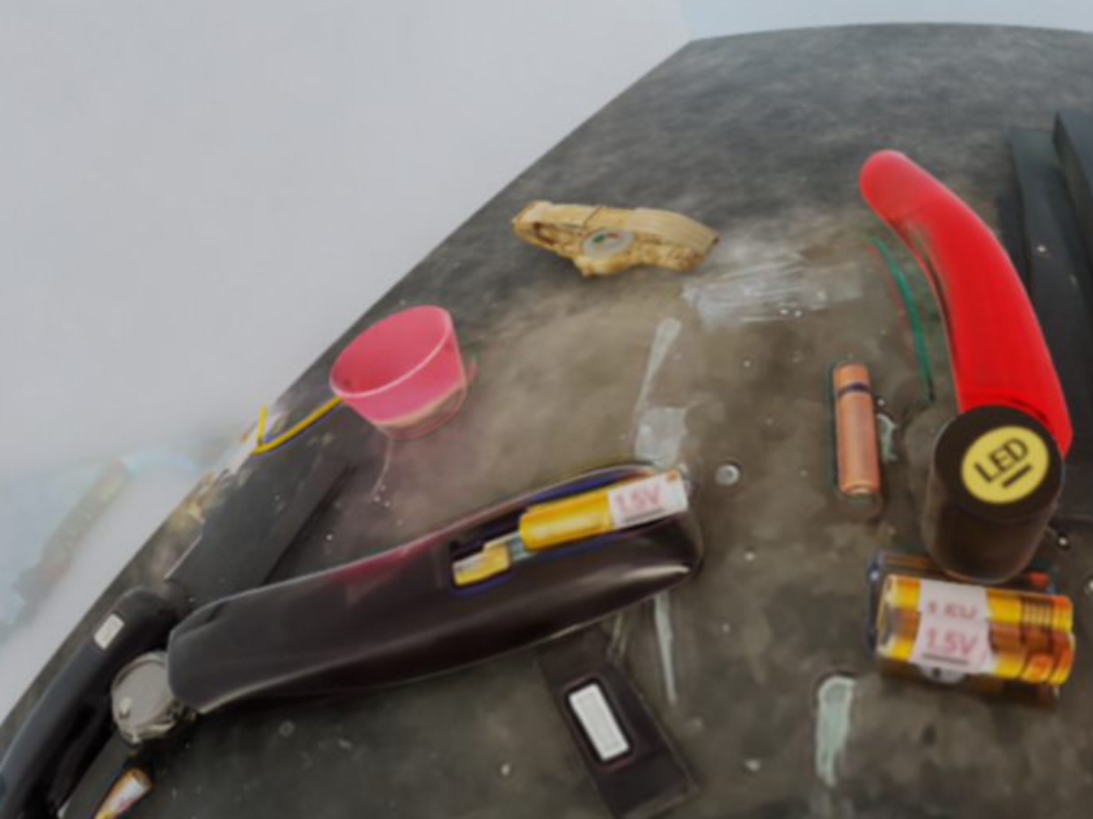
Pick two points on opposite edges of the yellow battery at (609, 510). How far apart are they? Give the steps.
Real size ~ 4.4 cm
Edge pixels: (521, 536), (688, 487)
Size in the image = sqrt((688 - 521)**2 + (536 - 487)**2) = 174 px
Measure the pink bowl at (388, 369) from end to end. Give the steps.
Real size ~ 4.9 cm
Edge pixels: (349, 404), (458, 349)
Size in the image = sqrt((458 - 349)**2 + (404 - 349)**2) = 122 px
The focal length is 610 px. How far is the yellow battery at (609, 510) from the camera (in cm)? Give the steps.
Distance = focal length * real size / size in the image = 610 * 4.4 / 174 = 15.4 cm
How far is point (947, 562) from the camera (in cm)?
11.6
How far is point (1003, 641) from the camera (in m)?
0.092
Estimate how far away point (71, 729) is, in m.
0.169
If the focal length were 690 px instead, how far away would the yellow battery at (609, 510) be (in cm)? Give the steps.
Distance = focal length * real size / size in the image = 690 * 4.4 / 174 = 17.4 cm
